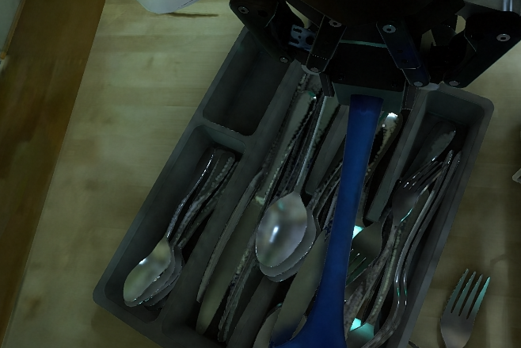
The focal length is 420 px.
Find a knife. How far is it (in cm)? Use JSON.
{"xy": [217, 280], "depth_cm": 39.0}
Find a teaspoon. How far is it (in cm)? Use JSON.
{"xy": [133, 284], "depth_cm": 36.2}
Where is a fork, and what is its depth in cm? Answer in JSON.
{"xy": [399, 208], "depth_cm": 36.5}
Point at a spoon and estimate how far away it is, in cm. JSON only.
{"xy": [273, 226], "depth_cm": 38.5}
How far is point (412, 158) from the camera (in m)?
0.406
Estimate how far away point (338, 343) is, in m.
0.247
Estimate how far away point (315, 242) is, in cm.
36.9
